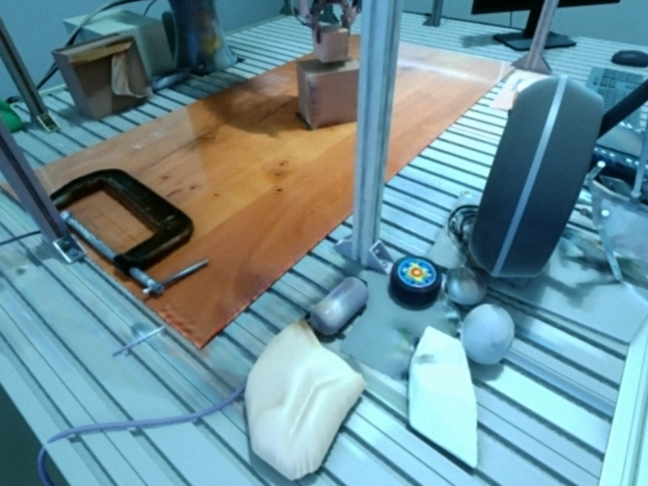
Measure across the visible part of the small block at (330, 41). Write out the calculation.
True size ≈ 7.9 cm
Edge pixels: (330, 25), (330, 61)
Size in the image = 61 - 25 = 36 px
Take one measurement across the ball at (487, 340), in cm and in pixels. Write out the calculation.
True size ≈ 6.7 cm
Edge pixels: (487, 304), (487, 364)
Size in the image = 364 - 304 = 60 px
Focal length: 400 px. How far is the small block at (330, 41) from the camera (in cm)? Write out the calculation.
Depth = focal length × true size / size in the image = 400 × 7.9 / 36 = 87.8 cm
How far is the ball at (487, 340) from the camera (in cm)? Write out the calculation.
Depth = focal length × true size / size in the image = 400 × 6.7 / 60 = 44.7 cm
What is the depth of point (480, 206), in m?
0.461
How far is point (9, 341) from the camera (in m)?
0.505
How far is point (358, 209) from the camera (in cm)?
53.7
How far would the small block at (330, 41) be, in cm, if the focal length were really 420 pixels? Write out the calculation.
Depth = focal length × true size / size in the image = 420 × 7.9 / 36 = 92.2 cm
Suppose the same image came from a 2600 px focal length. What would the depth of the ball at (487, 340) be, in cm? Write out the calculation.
Depth = focal length × true size / size in the image = 2600 × 6.7 / 60 = 290.3 cm
